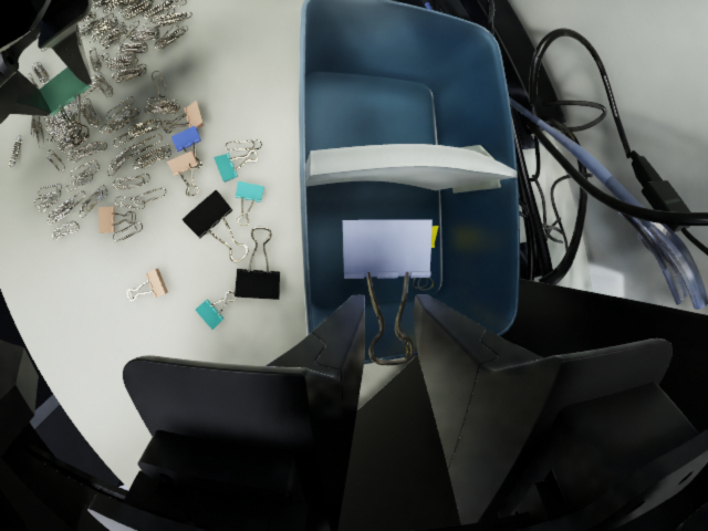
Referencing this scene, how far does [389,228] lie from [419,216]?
0.534 feet

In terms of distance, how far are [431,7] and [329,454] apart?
36.8 centimetres

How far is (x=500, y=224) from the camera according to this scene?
0.650 feet

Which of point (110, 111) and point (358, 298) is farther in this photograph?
point (110, 111)

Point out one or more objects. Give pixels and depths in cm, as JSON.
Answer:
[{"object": "black binder clip", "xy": [208, 212], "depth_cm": 21.8}, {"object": "black adapter", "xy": [656, 196], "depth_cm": 17.4}, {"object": "large light blue binder clip", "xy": [384, 242], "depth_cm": 11.6}]

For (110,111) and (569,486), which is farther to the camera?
(110,111)

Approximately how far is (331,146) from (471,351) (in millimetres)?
216

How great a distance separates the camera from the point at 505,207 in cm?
19.2

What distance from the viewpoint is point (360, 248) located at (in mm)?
117

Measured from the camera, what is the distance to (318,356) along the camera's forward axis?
0.209ft

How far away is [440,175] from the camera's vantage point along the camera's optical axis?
199 millimetres

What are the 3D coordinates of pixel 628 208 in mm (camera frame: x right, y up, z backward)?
(151, 31, -131)

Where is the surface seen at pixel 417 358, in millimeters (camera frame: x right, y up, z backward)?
(54, -79, -263)

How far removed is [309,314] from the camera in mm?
151

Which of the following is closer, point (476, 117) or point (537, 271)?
point (476, 117)

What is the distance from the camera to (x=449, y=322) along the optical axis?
0.080m

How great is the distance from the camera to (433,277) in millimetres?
278

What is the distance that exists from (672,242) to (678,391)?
0.104 m
